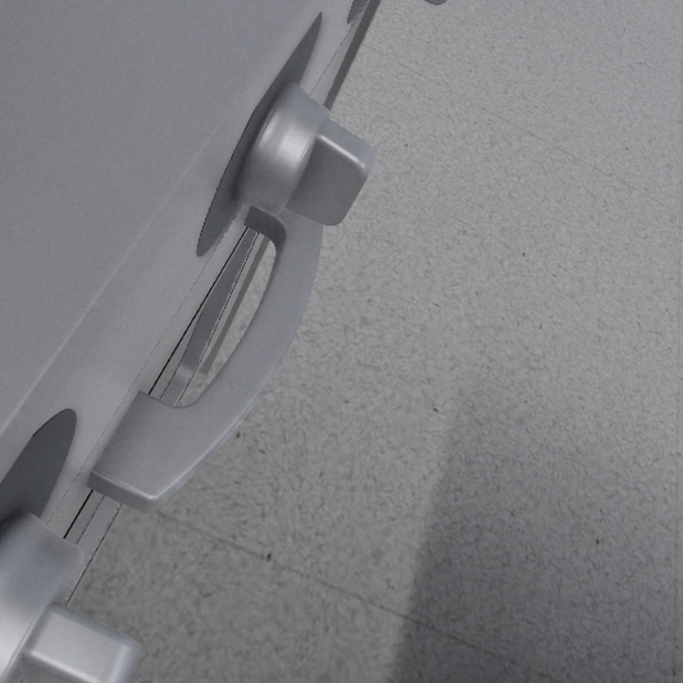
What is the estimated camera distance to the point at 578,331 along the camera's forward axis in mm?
785

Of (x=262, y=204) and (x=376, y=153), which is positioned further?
(x=376, y=153)

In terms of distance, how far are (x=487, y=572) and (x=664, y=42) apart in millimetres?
962

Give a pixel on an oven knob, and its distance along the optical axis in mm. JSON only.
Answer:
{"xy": [4, 640], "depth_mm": 89}

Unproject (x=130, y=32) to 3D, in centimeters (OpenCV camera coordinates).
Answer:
(-2.8, -4.1, 9.6)

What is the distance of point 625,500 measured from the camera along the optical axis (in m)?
0.70

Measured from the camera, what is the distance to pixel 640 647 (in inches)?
24.85

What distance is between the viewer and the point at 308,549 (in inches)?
22.49

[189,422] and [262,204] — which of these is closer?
[262,204]

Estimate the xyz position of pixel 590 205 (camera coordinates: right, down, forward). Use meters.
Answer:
(0.307, -0.168, 0.896)

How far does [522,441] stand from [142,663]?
37.7 centimetres

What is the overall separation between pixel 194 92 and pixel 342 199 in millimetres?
68

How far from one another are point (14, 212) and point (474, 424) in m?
0.63

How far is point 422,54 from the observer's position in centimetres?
92.3

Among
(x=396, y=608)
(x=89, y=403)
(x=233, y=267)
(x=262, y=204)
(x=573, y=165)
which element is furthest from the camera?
(x=573, y=165)

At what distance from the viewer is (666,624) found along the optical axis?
2.137ft

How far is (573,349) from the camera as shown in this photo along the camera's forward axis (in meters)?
0.77

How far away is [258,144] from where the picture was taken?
14.5cm
